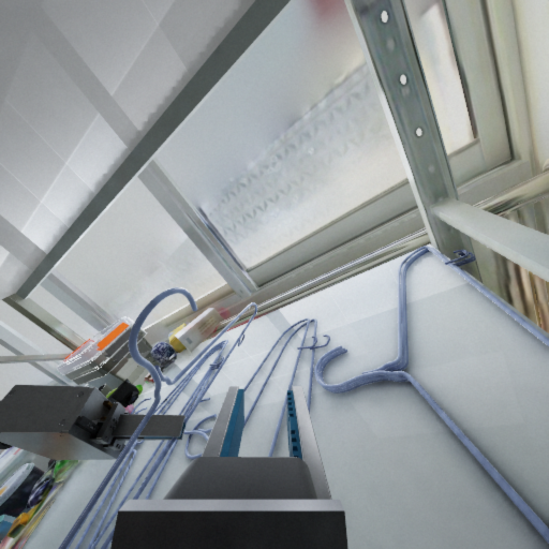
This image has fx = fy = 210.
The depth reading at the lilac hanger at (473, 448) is 161 mm.
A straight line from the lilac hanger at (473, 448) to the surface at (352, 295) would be 270 mm long.
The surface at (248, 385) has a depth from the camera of 372 mm.
